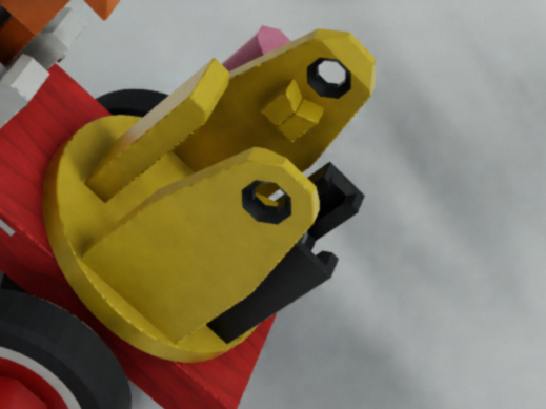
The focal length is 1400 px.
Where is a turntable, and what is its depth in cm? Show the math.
Pixel: (211, 237)
Edge pixels: (178, 87), (291, 303)
Apparent span = √((291 - 178)² + (303 - 87)²) = 244 px
Real span ≈ 5.1 cm
Distance = focal length × real span / apparent span = 1400 × 5.1 / 244 = 29.3 cm
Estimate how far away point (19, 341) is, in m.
0.280
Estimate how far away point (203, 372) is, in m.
0.310
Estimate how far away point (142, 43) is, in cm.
42.2
